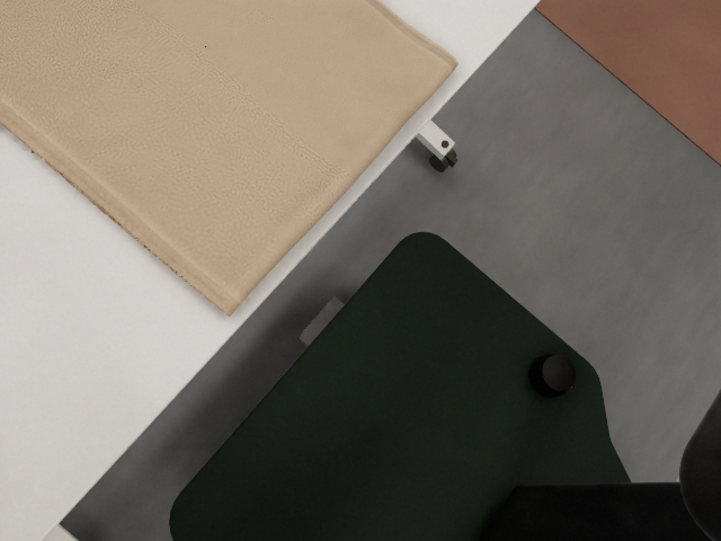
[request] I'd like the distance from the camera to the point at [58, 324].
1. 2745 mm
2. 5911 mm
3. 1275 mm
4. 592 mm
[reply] 4. 592 mm
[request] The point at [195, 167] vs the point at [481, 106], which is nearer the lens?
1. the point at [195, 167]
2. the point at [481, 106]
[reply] 1. the point at [195, 167]
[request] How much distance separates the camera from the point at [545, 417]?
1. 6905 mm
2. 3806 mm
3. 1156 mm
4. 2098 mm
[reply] 3. 1156 mm
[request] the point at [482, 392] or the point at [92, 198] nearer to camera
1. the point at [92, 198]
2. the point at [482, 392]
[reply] 1. the point at [92, 198]
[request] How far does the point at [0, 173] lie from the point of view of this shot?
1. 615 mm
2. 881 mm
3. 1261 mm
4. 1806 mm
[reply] 1. 615 mm
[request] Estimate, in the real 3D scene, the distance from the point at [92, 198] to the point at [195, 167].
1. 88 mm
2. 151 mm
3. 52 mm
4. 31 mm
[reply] 1. 88 mm
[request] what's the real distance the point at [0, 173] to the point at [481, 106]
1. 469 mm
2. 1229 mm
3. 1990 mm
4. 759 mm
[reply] 2. 1229 mm
